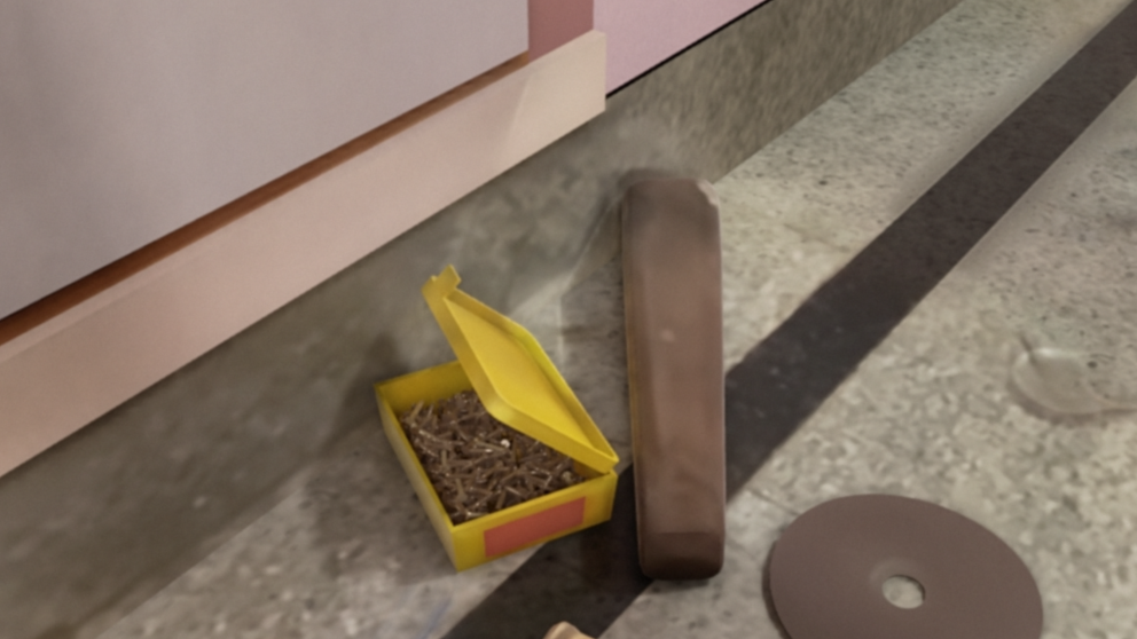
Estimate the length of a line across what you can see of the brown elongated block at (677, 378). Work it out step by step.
True size ~ 4.7 cm
Opposite edges: (629, 379), (724, 378)
Apparent size = sqrt((724 - 629)**2 + (379 - 378)**2) = 95 px
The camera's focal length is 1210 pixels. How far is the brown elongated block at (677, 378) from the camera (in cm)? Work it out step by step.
Depth = focal length * true size / apparent size = 1210 * 4.7 / 95 = 59.9 cm
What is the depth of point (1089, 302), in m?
0.738
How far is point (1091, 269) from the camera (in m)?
0.765
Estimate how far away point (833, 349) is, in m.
0.692
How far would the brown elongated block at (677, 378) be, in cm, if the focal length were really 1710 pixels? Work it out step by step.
Depth = focal length * true size / apparent size = 1710 * 4.7 / 95 = 84.6 cm
